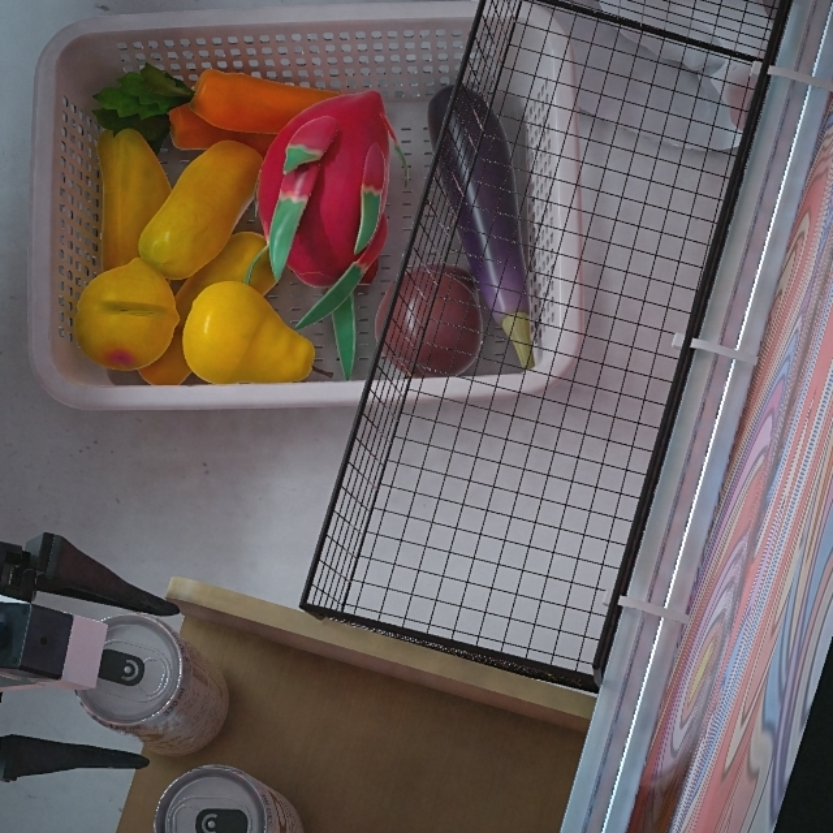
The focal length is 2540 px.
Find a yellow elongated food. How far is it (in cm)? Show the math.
Position in the image: (224, 191)
Edge pixels: (173, 188), (232, 229)
Size in the image = sqrt((232 - 173)^2 + (229 - 188)^2) = 72 px
Actual size: about 4.7 cm
Depth = focal length * actual size / size in the image = 2540 * 4.7 / 72 = 165.8 cm
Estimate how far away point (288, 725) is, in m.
1.335
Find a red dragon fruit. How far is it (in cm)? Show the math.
Position in the image: (320, 169)
Edge pixels: (254, 204), (385, 242)
Size in the image = sqrt((385 - 254)^2 + (242 - 204)^2) = 136 px
Actual size: about 9.2 cm
Depth = focal length * actual size / size in the image = 2540 * 9.2 / 136 = 171.8 cm
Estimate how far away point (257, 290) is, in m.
1.684
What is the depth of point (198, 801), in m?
1.187
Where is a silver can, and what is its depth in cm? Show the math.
Position in the image: (142, 707)
Edge pixels: (127, 737), (181, 635)
Size in the image = sqrt((181 - 127)^2 + (737 - 635)^2) = 115 px
Actual size: about 5.7 cm
Depth = focal length * actual size / size in the image = 2540 * 5.7 / 115 = 125.9 cm
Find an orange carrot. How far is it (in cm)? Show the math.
Position in the image: (264, 98)
Edge pixels: (214, 126), (221, 71)
Size in the image = sqrt((221 - 214)^2 + (126 - 71)^2) = 55 px
Actual size: about 3.6 cm
Depth = focal length * actual size / size in the image = 2540 * 3.6 / 55 = 166.3 cm
